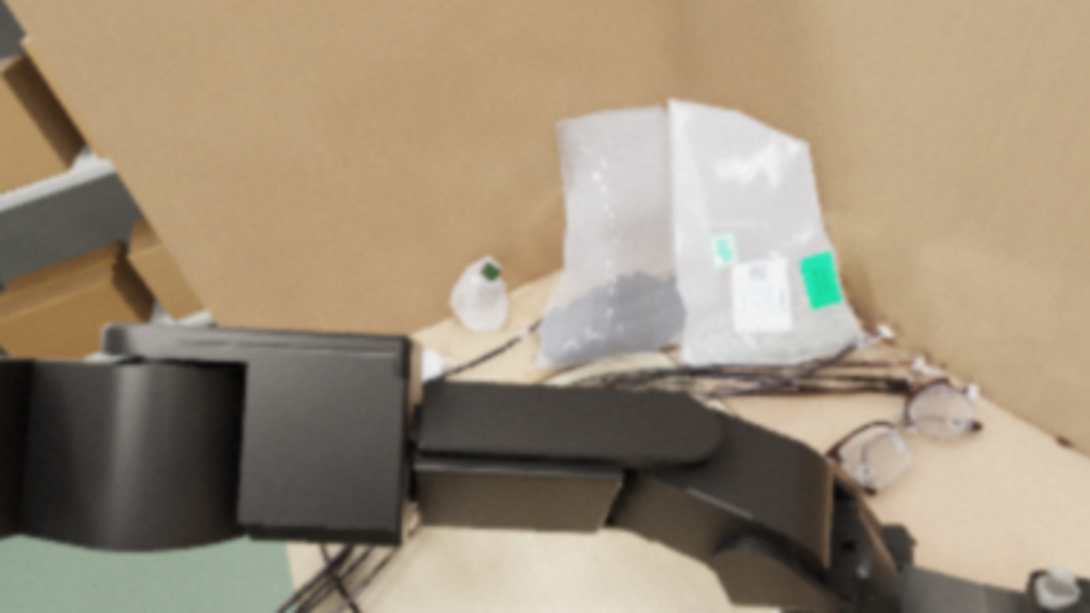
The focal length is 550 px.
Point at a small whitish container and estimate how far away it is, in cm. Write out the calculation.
Pixel: (469, 305)
Endpoints: (472, 266), (485, 332)
Size in pixels = √((485 − 472)² + (332 − 266)²) = 67 px
Actual size ≈ 8.4 cm
Depth = focal length × actual size / size in pixels = 550 × 8.4 / 67 = 69.0 cm
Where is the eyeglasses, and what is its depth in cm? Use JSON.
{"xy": [938, 412], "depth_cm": 45.8}
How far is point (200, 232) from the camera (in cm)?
55.0
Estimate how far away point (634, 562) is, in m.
0.45
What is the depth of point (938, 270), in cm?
47.9
